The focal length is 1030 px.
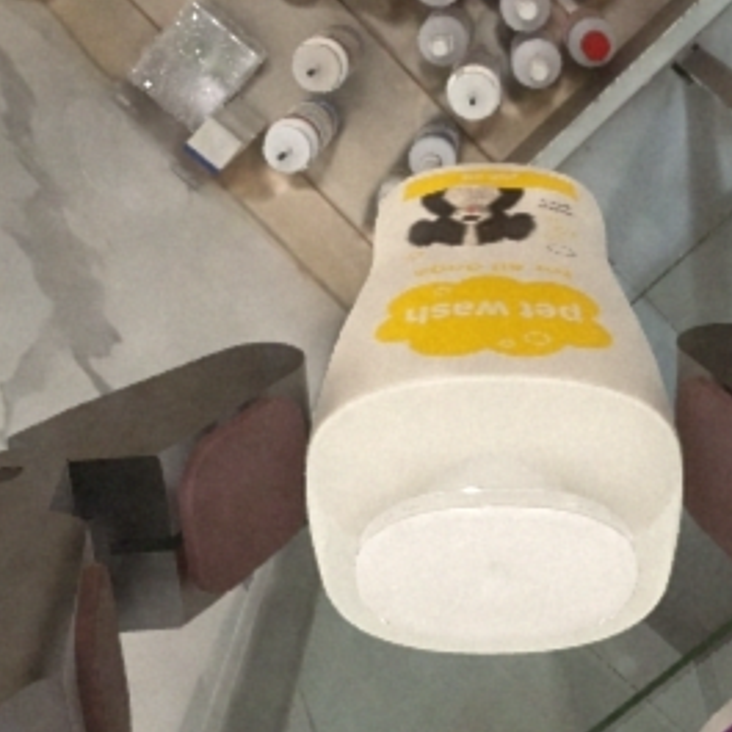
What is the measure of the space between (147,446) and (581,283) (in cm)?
10.9

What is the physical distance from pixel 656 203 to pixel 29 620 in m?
0.92

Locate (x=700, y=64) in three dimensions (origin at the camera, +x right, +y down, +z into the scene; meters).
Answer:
(0.294, -0.265, 0.853)

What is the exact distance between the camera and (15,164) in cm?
89.3

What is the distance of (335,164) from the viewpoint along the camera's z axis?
3.667 ft

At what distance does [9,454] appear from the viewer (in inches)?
7.04

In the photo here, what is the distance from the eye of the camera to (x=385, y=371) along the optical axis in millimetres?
201

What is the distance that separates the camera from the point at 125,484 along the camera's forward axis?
0.18m

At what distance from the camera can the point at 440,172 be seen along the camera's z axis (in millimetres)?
332

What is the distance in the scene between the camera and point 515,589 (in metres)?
0.17

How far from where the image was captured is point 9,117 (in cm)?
93.8

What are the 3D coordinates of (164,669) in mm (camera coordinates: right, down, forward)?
(-110, 168, 644)
